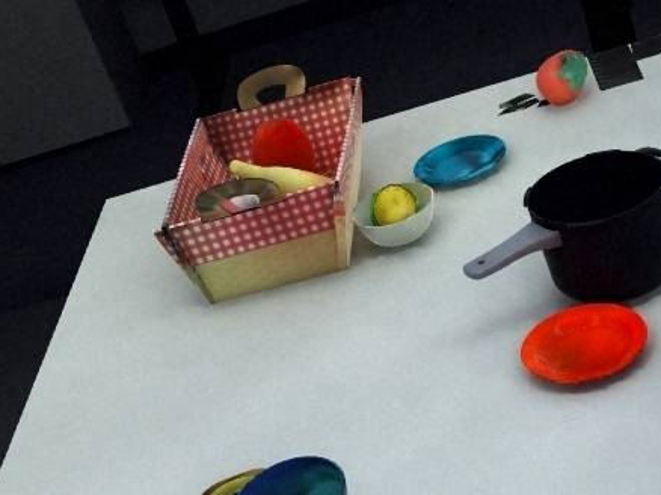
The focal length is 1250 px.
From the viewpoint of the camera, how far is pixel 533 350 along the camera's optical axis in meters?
0.96

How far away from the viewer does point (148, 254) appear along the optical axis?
53.66 inches

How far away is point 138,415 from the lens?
3.568 feet

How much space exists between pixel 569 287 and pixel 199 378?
0.34 meters

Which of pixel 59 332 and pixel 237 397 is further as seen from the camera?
pixel 59 332

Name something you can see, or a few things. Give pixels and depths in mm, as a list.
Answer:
- toy strawberry [571,65]: 1331 mm
- picnic basket [325,236]: 1164 mm
- black container [621,245]: 953 mm
- red disc [578,350]: 954 mm

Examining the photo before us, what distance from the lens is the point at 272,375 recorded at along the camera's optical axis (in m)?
1.07

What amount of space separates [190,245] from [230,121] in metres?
0.24

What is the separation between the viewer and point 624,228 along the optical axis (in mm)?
946

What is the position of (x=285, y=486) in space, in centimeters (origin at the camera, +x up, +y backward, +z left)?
(-15.6, -82.0, 2.9)

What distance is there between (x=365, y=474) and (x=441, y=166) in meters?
0.47

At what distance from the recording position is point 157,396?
1.10m

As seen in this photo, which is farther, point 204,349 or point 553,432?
point 204,349

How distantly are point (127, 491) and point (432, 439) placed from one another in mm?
251

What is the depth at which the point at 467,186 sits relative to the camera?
125.6 cm

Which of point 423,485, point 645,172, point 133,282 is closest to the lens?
point 423,485

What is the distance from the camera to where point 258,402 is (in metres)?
1.04

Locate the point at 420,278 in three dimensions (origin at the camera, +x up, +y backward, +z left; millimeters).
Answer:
(-28, -1131, -81)
